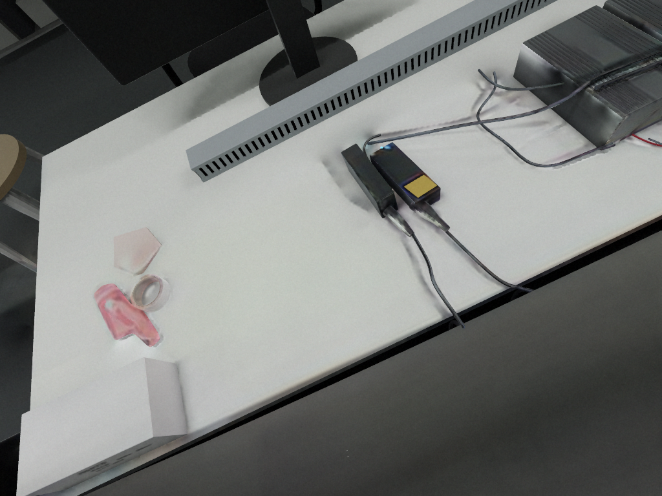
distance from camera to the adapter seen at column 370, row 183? 45.9 centimetres
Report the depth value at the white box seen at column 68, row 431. 39.3 centimetres
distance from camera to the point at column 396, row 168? 47.7 centimetres
